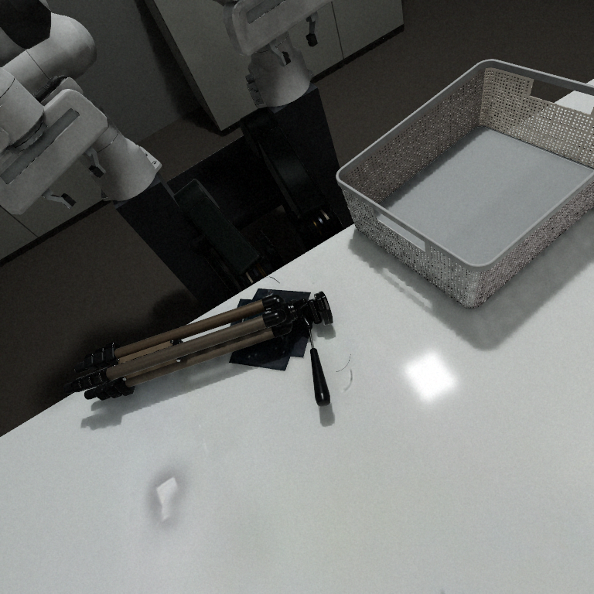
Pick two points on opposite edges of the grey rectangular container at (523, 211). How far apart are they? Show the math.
True size ≈ 32.0 cm
Edge pixels: (426, 102), (550, 243)
Size in pixels = √((550 − 426)² + (243 − 102)²) = 188 px
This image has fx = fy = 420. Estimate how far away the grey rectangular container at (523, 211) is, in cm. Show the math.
Depth = focal length × true size ÷ size in pixels = 420 × 32.0 ÷ 188 = 71.5 cm
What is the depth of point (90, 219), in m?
2.31
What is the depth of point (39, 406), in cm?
167.8
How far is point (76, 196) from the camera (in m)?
2.22
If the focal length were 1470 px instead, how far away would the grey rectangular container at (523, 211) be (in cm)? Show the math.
Depth = focal length × true size ÷ size in pixels = 1470 × 32.0 ÷ 188 = 250.2 cm
